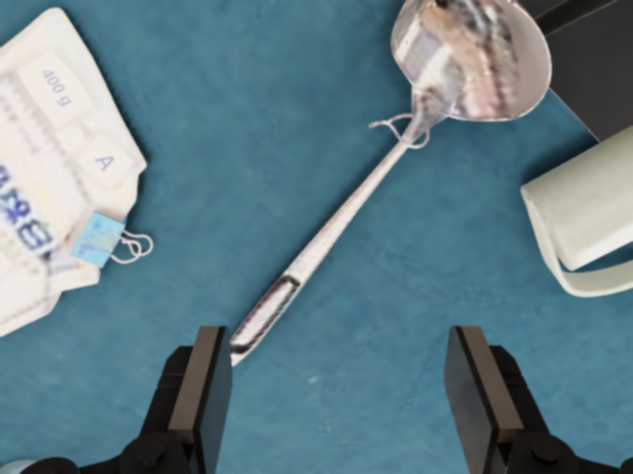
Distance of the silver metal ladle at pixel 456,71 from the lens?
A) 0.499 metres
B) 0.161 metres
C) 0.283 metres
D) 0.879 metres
C) 0.283 metres
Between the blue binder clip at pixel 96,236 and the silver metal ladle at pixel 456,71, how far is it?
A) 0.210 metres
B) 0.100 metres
A) 0.210 metres
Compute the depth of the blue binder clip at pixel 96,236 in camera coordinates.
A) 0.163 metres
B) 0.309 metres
B) 0.309 metres
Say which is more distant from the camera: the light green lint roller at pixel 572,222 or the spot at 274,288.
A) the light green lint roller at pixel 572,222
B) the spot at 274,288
B) the spot at 274,288
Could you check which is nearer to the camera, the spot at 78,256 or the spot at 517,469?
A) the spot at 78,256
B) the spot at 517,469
B) the spot at 517,469
